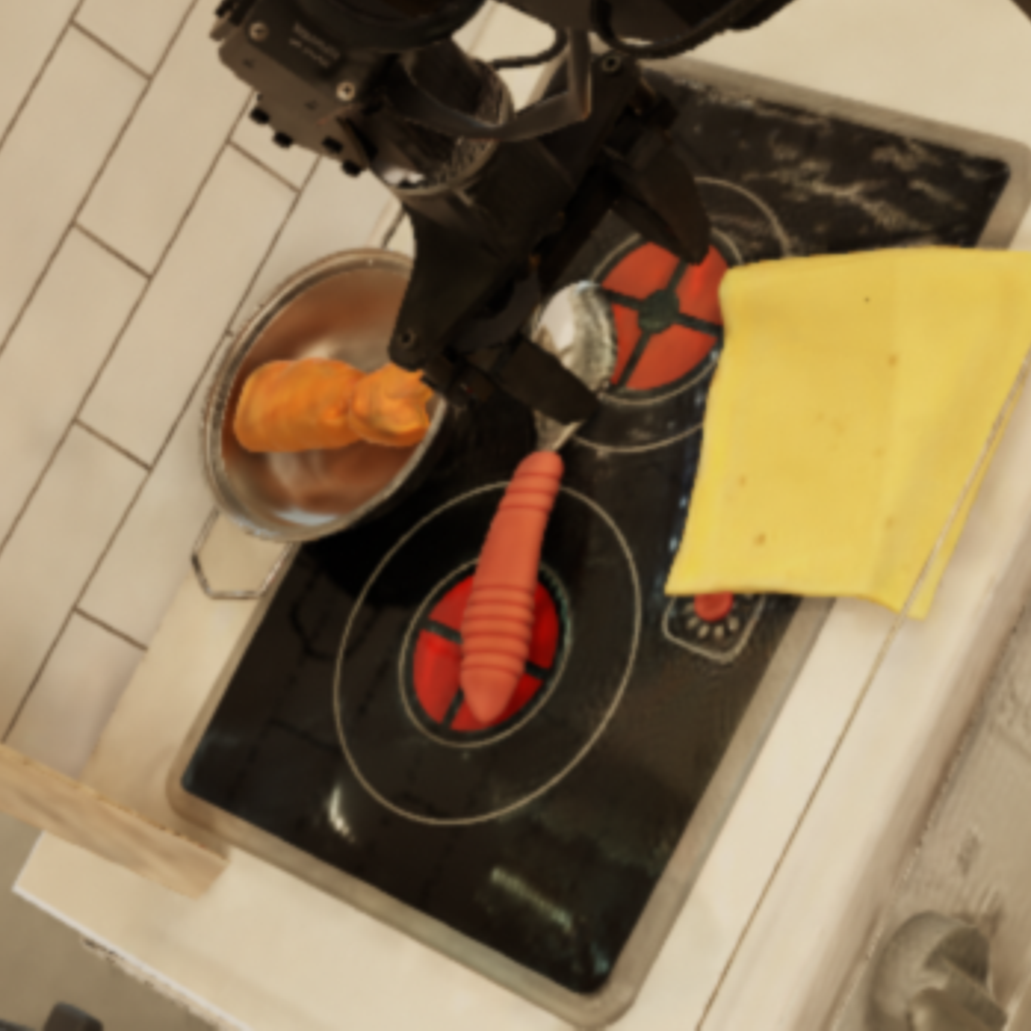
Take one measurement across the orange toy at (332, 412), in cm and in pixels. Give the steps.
Physical size: about 2.7 cm
Edges: (332, 361), (332, 449)
Size in the image = 449 - 361 = 88 px
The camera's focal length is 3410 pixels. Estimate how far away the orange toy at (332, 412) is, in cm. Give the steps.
Distance from the camera = focal length * physical size / size in the image = 3410 * 2.7 / 88 = 104.6 cm
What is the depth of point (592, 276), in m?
1.05
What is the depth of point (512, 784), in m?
0.98
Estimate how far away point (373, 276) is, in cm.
106.7
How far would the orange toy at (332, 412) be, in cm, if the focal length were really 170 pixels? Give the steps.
Distance from the camera = focal length * physical size / size in the image = 170 * 2.7 / 88 = 5.2 cm
